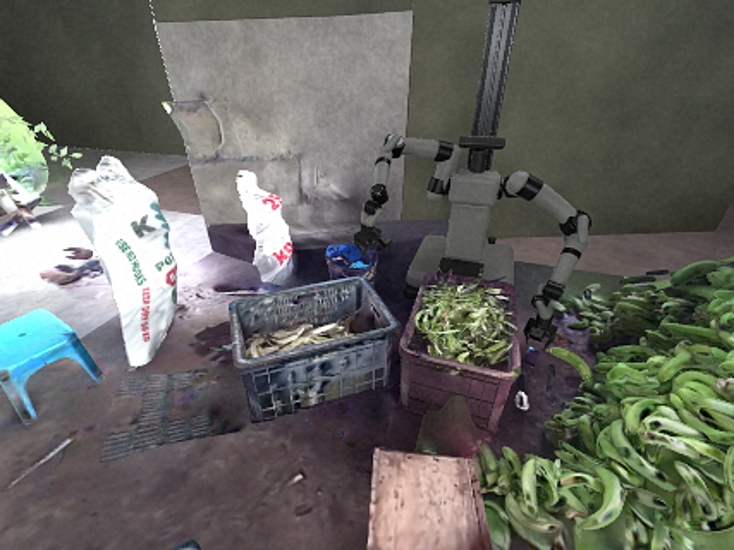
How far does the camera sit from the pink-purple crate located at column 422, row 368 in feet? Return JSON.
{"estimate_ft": 3.7}

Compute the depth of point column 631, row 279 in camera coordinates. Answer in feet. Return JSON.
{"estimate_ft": 5.3}

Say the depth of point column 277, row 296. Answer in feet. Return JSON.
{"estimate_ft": 4.4}

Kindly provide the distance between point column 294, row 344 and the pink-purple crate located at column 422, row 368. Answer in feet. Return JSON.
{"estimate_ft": 1.5}

